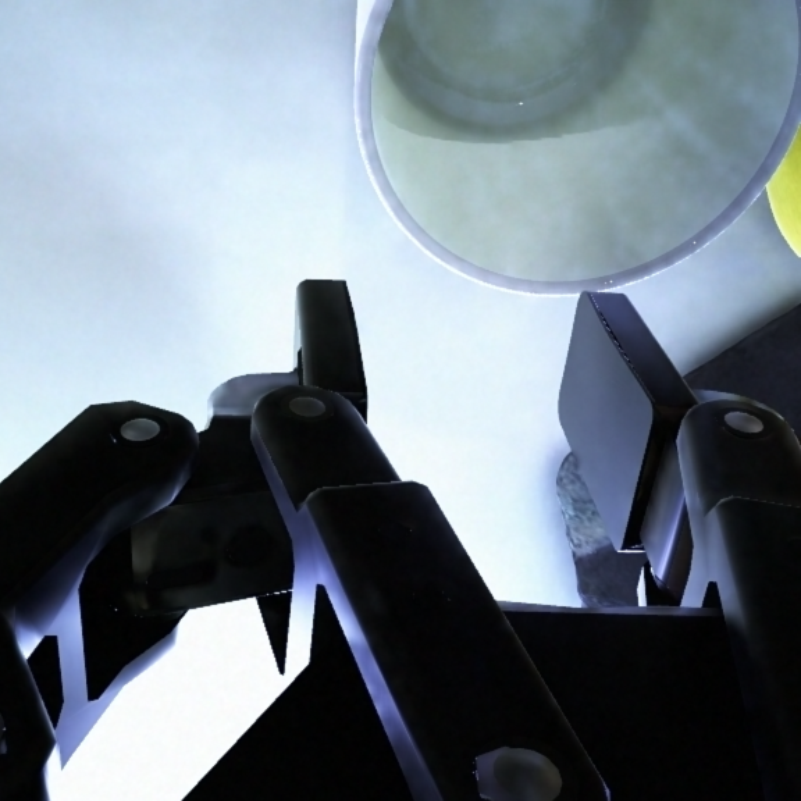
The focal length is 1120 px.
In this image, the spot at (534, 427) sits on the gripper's right.
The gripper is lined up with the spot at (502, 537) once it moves six centimetres to the right and seventeen centimetres down.
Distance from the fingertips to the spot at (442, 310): twenty centimetres.
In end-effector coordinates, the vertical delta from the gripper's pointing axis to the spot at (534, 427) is twelve centimetres down.
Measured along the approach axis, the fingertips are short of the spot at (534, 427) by eighteen centimetres.
